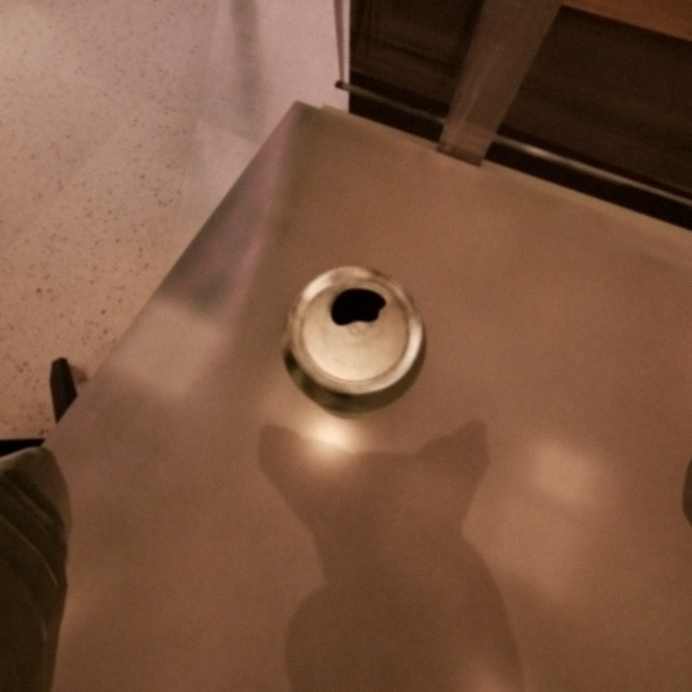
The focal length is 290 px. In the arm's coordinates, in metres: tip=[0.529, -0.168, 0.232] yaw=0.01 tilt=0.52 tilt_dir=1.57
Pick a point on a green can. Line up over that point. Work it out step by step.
Green can: pixel (357, 339)
Spot straight below the gripper: (358, 429)
Error right in the picture ≈ -0.005 m
Error up in the picture ≈ 0.036 m
Picture right, in the arm's axes = (cos(yaw), sin(yaw)) = (cos(0.01), sin(0.01)) = (1.000, 0.010)
Picture up, in the arm's axes = (-sin(yaw), cos(yaw)) = (-0.010, 1.000)
Move = error right · picture right + error up · picture up = -0.005 · (1.000, 0.010) + 0.036 · (-0.010, 1.000) = (-0.005, 0.036) m
Target = tip + move = (0.529, -0.168) + (-0.005, 0.036) = (0.524, -0.132) m
Length of the move = √((-0.005)² + 0.036²) = 0.036 m
Already lined up (within 0.02 m)? 0.036 ≥ 0.02, so no
